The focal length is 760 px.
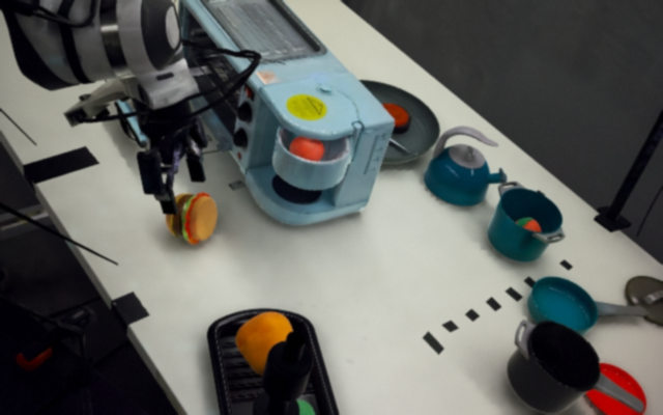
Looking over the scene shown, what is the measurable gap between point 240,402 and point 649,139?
0.853m

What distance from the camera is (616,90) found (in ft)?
5.564

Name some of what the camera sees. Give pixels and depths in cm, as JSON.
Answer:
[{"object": "teal kettle", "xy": [469, 185], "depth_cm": 138.4}, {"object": "toy burger", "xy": [204, 215], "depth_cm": 117.4}, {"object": "light blue kitchen appliance", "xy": [307, 192], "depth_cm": 128.4}, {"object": "small teal saucepan", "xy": [567, 310], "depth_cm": 126.4}, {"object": "kettle lid", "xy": [473, 160], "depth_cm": 139.4}, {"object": "teal pot", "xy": [543, 210], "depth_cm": 136.3}]

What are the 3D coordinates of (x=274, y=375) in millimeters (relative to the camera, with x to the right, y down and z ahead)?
(-42, 122, 552)

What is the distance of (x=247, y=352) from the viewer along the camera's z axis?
0.999 m

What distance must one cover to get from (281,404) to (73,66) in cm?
48.0

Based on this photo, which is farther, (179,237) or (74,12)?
(179,237)

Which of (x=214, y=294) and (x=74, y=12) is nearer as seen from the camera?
(x=74, y=12)

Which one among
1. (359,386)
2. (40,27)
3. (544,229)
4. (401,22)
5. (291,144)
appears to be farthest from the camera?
(401,22)

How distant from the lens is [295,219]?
1.256m

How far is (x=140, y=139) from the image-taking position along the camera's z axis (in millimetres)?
1286

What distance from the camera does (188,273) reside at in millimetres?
1154

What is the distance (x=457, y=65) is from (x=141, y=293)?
4.006ft

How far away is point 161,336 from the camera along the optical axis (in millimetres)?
1061

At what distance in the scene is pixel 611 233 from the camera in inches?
56.95

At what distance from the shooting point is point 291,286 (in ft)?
3.867

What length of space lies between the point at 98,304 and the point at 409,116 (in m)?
1.007

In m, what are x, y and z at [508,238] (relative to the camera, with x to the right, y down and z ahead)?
(0.303, 0.052, 1.303)
